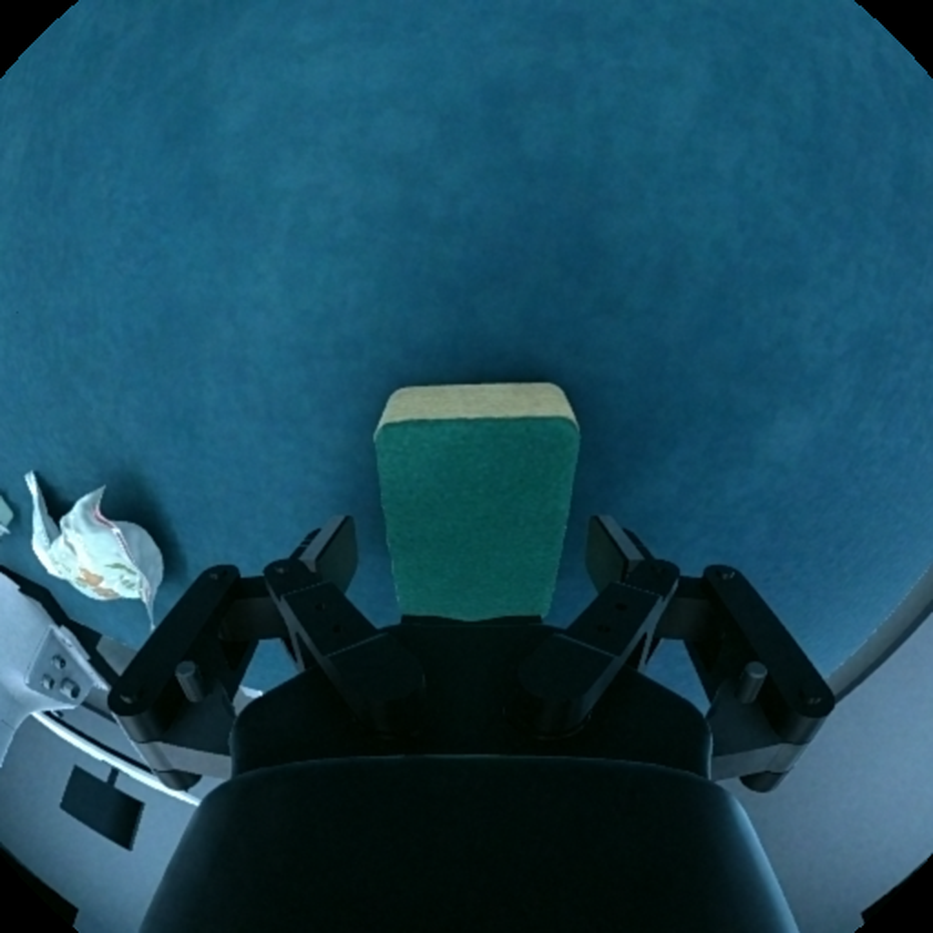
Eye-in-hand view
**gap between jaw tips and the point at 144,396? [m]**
Close to 0.163 m.

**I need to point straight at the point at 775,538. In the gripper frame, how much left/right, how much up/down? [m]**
The in-plane displacement from the gripper axis to the point at 775,538 amounts to 0.180 m to the right and 0.029 m down.

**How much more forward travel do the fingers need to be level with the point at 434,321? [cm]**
0.6 cm forward.

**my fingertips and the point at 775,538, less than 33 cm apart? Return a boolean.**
true

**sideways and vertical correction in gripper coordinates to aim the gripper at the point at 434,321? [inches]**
Move the gripper 0.5 in to the left and 3.0 in up.

